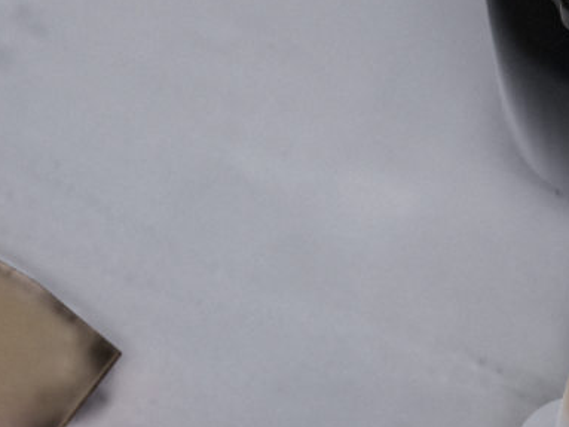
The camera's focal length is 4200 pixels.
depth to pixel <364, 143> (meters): 1.34
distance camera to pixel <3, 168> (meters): 1.34
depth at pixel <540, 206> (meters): 1.32
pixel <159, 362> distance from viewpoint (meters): 1.32
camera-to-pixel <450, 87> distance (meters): 1.34
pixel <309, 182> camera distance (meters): 1.33
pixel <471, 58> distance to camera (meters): 1.34
